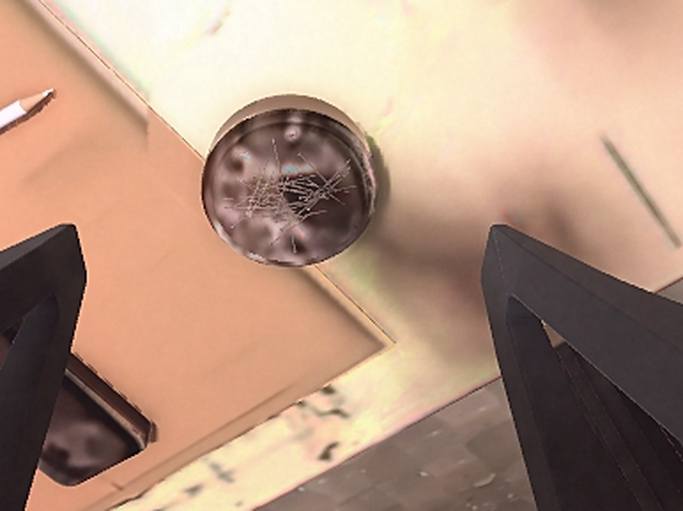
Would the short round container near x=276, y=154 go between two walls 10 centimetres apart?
Yes
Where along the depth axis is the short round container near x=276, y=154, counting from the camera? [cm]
Around 26.9 centimetres
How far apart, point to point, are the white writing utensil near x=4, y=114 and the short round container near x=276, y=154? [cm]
Around 13.1 centimetres
